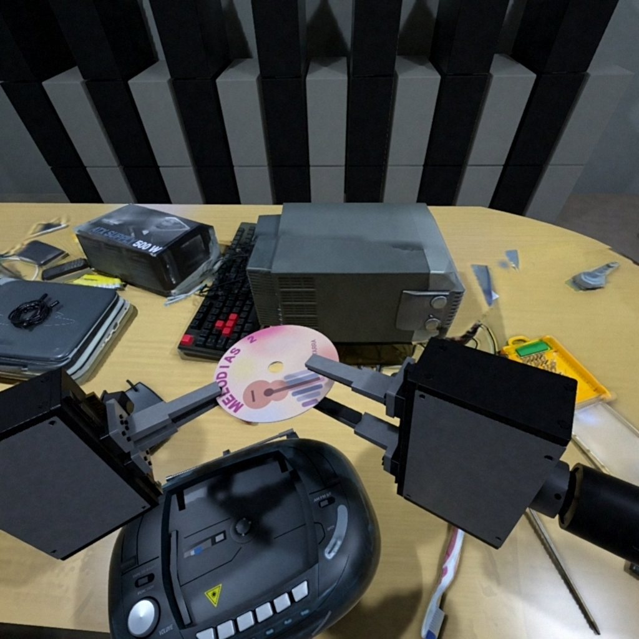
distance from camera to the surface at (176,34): 61.4 inches
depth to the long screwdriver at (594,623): 15.4 inches
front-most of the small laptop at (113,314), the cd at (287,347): The cd
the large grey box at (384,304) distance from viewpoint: 20.5 inches
